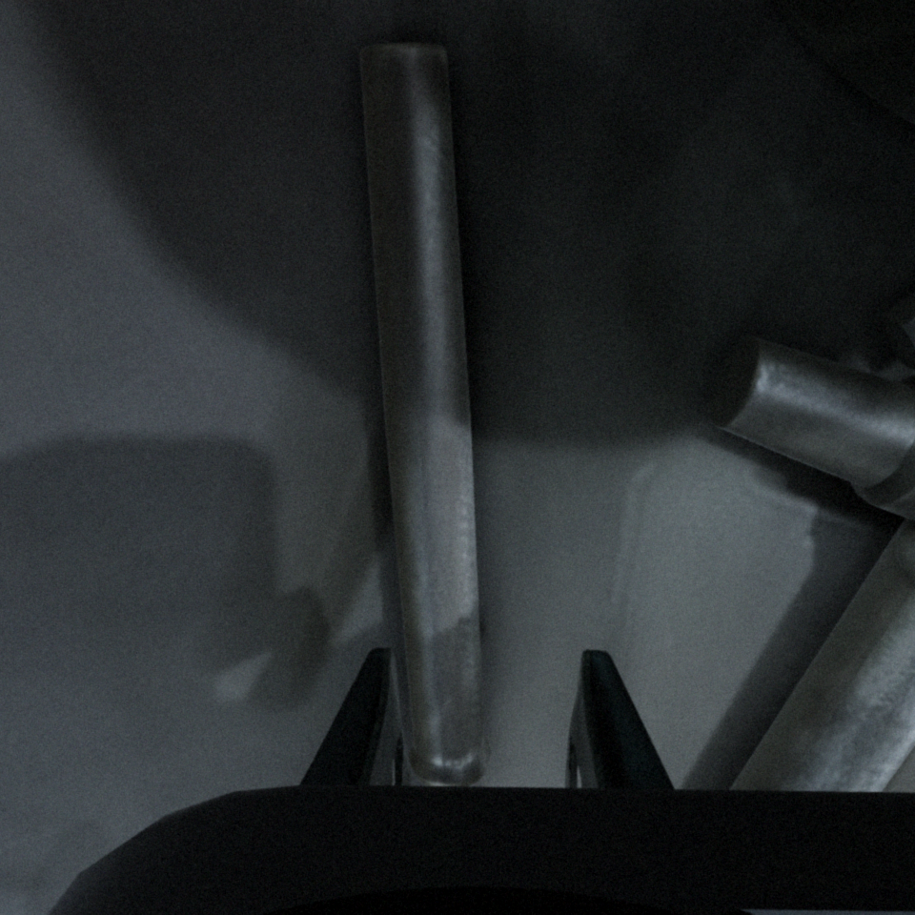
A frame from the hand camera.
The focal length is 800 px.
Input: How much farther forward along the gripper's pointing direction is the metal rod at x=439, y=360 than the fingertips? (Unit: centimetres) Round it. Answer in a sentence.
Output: The approach-axis offset between the TCP and the metal rod at x=439, y=360 is 4 centimetres.
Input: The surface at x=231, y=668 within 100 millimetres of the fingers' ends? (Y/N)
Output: Y
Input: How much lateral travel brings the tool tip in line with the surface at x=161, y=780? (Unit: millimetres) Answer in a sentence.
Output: Measured sideways from the fingers, the position of the surface at x=161, y=780 is 71 millimetres left.
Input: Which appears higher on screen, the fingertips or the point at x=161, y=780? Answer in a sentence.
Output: In the image, the fingertips appear higher than the point at x=161, y=780.
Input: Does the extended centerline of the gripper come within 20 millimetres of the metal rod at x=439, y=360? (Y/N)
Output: N
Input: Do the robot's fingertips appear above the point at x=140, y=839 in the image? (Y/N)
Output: Y.
